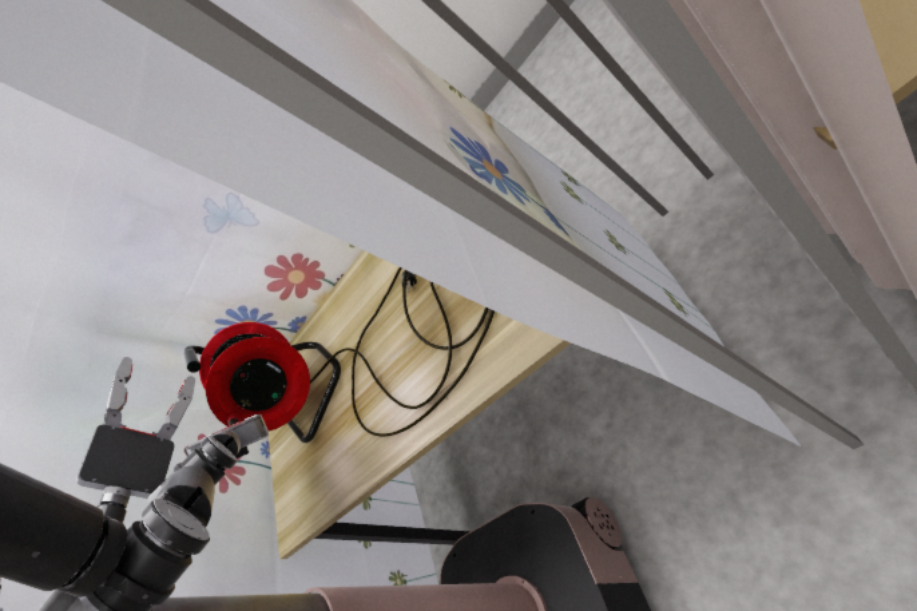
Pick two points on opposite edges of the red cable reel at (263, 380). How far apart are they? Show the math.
Real span ≈ 35.5 cm
Opposite edges: (183, 353), (328, 403)
Span in the image = √((328 - 183)² + (403 - 353)²) = 153 px
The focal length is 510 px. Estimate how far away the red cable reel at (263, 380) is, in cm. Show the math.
Distance = focal length × real span / span in the image = 510 × 35.5 / 153 = 118.3 cm
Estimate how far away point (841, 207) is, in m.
0.710
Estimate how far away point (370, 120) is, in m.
0.294
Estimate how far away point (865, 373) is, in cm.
105.7
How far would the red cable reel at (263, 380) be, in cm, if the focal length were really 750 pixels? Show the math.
Distance = focal length × real span / span in the image = 750 × 35.5 / 153 = 174.0 cm
